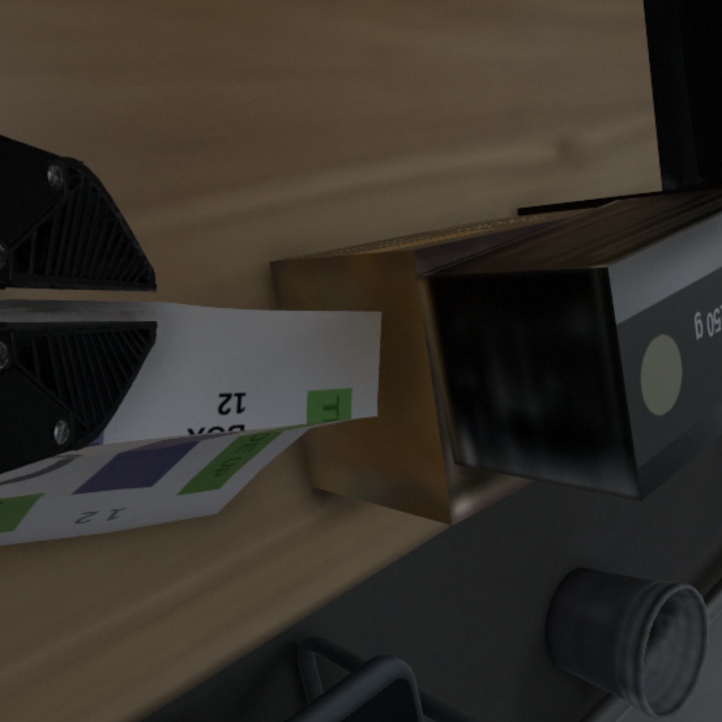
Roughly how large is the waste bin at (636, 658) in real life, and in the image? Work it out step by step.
Actual size ~ 35.3 cm
Opposite edges: (553, 592), (703, 667)
Size in the image = sqrt((703 - 553)**2 + (667 - 592)**2) = 168 px
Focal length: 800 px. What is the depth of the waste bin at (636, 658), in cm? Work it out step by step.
Distance from the camera = focal length * actual size / size in the image = 800 * 35.3 / 168 = 168.1 cm
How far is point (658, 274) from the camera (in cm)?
24.1
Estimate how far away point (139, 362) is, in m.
0.184
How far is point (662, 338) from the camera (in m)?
0.245
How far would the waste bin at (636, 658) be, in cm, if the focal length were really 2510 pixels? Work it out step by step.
Distance from the camera = focal length * actual size / size in the image = 2510 * 35.3 / 168 = 527.4 cm
